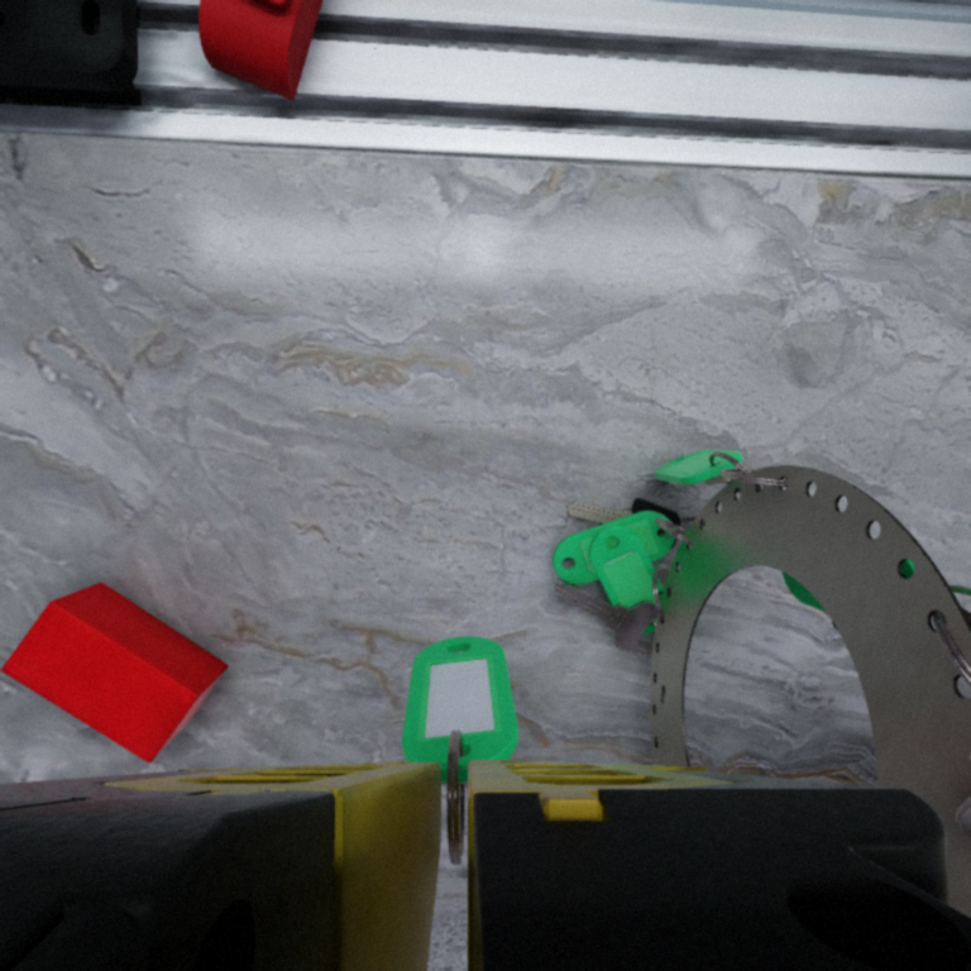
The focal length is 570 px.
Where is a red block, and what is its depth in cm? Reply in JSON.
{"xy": [142, 685], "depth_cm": 19.8}
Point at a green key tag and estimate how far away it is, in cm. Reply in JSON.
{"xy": [458, 709], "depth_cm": 11.4}
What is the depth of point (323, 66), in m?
0.221
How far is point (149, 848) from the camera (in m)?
0.019
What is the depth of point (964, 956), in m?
0.021
